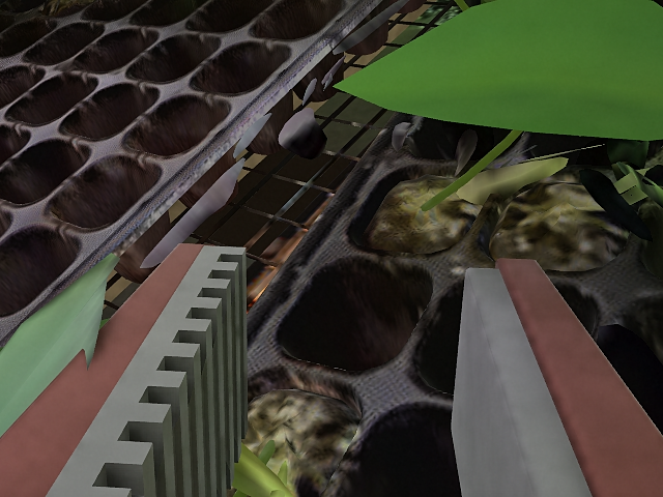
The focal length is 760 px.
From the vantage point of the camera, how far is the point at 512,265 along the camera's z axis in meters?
0.071

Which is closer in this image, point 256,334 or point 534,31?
point 534,31

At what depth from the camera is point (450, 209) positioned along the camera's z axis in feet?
0.738

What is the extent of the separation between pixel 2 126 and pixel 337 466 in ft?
0.848

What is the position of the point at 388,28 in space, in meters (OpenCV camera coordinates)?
(0.031, -0.119, 0.410)

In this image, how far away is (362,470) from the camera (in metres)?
0.171

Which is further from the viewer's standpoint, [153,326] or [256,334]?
[256,334]

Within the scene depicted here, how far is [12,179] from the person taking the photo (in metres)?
0.325

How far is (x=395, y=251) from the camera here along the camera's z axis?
22.5 cm

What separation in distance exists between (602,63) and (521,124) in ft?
0.038

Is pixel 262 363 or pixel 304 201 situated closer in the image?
pixel 262 363

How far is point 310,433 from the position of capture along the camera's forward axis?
181 millimetres

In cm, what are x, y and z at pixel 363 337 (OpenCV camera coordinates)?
(1.0, 2.7, 23.5)

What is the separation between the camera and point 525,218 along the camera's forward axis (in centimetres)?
21.1

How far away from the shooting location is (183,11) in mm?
424

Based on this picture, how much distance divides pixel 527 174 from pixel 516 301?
0.527ft

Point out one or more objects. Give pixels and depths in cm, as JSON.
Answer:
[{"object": "long greenhouse bench", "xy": [328, 166], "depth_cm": 33.3}, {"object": "seedling", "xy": [512, 61], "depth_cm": 6.8}]

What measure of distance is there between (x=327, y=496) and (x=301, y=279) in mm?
74
